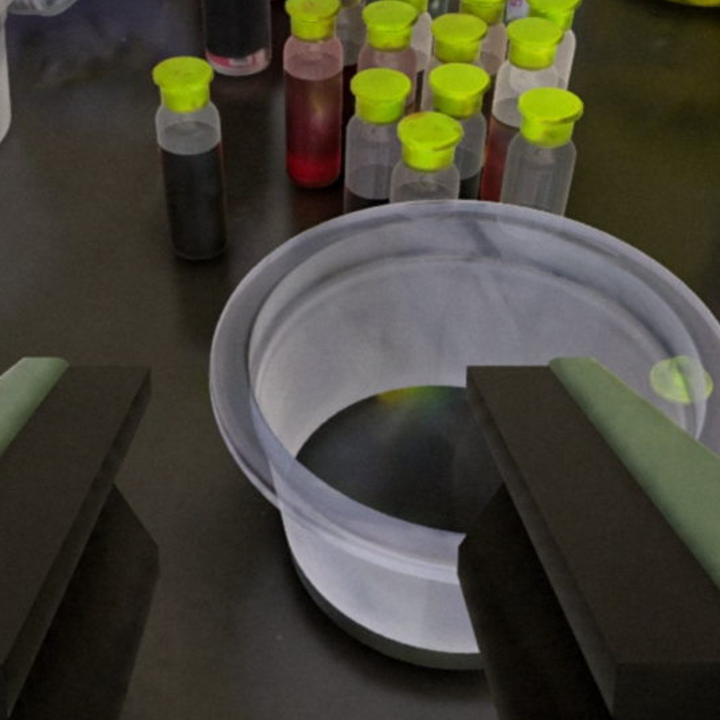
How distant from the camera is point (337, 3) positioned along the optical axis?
315 millimetres

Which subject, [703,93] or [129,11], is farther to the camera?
[129,11]

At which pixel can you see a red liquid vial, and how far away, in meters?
[321, 73], 0.321 meters

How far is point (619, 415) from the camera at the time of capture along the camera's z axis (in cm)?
8.2

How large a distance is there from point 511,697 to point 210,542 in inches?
6.91

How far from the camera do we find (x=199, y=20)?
43.2 cm

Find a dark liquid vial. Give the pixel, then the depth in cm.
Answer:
(202,186), 30.2 cm

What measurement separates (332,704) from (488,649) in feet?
0.464

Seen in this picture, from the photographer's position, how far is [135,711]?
0.704ft

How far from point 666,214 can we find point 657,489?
0.293m

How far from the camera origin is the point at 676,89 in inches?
15.87

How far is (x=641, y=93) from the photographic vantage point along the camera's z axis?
400mm

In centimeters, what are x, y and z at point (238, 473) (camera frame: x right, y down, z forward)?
(-3.0, 2.8, 26.1)

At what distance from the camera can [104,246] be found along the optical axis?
32.4cm

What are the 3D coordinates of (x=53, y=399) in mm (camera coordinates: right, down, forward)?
(-25, 3, 86)

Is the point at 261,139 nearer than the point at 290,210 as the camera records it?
No

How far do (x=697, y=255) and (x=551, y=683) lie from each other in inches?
10.94

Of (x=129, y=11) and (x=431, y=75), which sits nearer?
(x=431, y=75)

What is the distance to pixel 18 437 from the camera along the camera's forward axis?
3.06 inches
